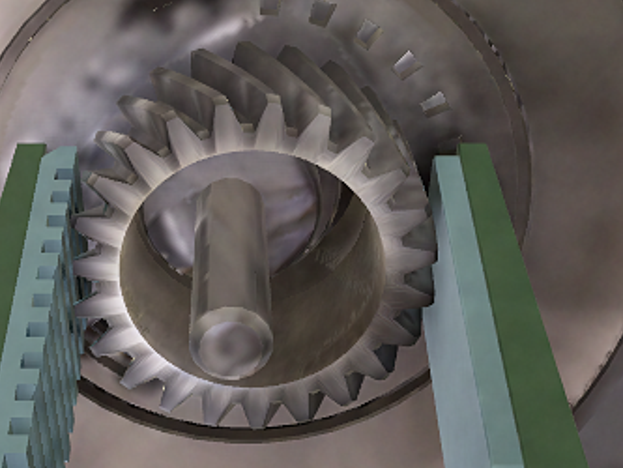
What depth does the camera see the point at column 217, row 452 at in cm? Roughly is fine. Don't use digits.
eighteen centimetres
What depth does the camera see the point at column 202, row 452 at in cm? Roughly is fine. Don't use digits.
eighteen centimetres
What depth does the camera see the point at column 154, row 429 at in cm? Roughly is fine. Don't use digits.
eighteen centimetres
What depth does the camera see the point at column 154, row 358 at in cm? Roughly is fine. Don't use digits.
fifteen centimetres
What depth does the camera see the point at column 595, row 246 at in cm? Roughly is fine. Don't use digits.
seventeen centimetres
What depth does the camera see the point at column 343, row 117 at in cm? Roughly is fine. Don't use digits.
fourteen centimetres
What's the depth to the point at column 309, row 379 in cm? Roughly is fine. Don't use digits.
fifteen centimetres
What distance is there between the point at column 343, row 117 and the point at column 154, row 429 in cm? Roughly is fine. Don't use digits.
six centimetres
